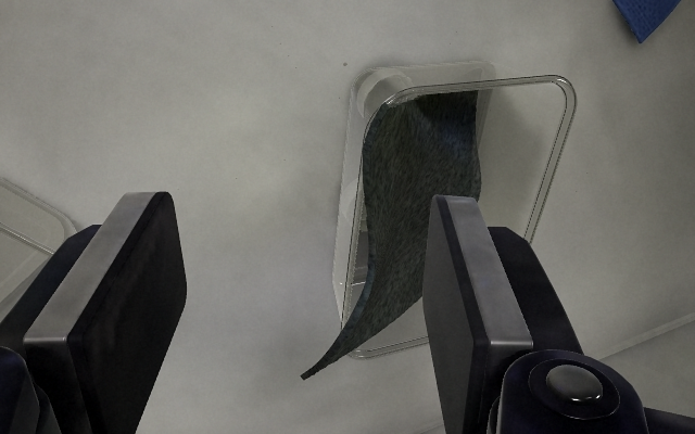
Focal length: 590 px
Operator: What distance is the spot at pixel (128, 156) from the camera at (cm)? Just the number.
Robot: 27.4
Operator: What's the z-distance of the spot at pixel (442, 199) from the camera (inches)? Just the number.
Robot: 3.5
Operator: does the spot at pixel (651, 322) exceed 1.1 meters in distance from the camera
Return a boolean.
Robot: false
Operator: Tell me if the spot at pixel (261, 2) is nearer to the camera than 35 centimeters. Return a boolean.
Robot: true
